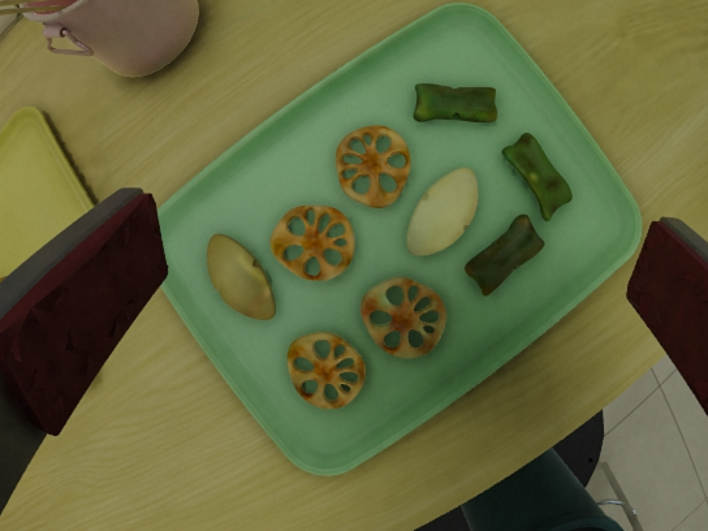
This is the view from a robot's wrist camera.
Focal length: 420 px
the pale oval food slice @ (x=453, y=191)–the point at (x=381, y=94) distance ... 8 centimetres
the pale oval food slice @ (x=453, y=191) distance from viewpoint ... 26 centimetres
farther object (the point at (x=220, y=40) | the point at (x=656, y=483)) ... the point at (x=656, y=483)
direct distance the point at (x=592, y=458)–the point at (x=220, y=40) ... 94 centimetres
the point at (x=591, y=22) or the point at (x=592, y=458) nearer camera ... the point at (x=591, y=22)
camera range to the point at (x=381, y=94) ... 27 centimetres
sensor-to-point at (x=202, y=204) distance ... 28 centimetres
